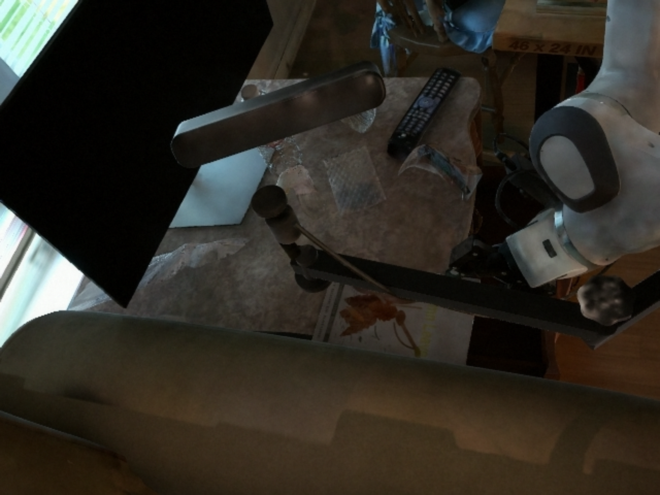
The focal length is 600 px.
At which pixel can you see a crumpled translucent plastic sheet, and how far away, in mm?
(211,250), 1007 mm

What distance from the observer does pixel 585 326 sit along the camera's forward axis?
433mm

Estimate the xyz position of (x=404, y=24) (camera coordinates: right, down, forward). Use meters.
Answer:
(0.181, -0.540, 1.442)

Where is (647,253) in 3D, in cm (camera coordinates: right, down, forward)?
(75.4, 1.3, 141.9)

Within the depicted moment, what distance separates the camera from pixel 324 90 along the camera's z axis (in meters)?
0.448

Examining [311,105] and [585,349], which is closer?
[311,105]

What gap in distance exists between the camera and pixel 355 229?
3.240 ft

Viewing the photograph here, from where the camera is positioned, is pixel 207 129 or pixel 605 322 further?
pixel 207 129

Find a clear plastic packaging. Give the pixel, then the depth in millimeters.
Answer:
[311, 199], 1018 millimeters

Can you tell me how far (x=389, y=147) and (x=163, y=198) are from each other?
39.0cm

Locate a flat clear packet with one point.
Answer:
(364, 190)

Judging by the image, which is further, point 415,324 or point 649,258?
point 649,258

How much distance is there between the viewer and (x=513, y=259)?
0.728m

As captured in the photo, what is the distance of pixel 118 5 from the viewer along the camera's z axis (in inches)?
29.60

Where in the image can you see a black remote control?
(422, 118)

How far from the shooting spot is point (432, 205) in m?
0.974

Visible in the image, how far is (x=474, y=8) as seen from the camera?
1323 millimetres

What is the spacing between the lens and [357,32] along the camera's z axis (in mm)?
2079

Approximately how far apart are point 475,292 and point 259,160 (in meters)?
0.720

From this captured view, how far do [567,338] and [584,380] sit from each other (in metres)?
0.100

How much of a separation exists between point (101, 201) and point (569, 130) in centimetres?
58.0
